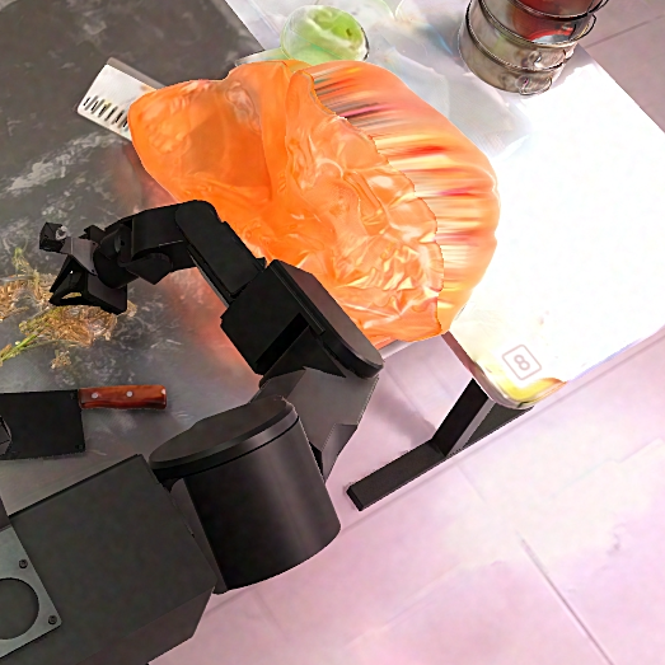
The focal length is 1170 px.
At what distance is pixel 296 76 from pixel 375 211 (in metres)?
0.235

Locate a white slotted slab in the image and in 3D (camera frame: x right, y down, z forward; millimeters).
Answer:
(107, 83), at (-336, -372, 1722)

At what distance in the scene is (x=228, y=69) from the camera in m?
1.795

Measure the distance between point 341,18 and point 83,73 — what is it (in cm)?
44.0

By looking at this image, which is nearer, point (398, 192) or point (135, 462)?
point (135, 462)

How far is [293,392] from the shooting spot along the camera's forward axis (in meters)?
1.032

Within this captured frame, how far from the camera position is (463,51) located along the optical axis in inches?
78.12

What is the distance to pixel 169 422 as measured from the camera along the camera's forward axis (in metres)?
1.467

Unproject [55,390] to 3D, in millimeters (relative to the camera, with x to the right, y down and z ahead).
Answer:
(-343, 72, 1445)

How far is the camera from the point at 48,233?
4.445ft

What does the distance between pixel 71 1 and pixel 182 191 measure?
440 millimetres

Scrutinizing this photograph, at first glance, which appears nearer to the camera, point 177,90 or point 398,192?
point 398,192

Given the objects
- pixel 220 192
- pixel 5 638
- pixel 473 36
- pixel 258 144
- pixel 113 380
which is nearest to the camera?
pixel 5 638

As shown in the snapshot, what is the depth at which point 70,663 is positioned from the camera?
75.1 centimetres

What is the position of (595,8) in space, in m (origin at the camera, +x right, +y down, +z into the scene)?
(0.424, -0.522, 1.864)

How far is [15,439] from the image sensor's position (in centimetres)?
140.3

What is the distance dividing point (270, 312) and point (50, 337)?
37.5 centimetres

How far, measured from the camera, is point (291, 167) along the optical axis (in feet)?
5.023
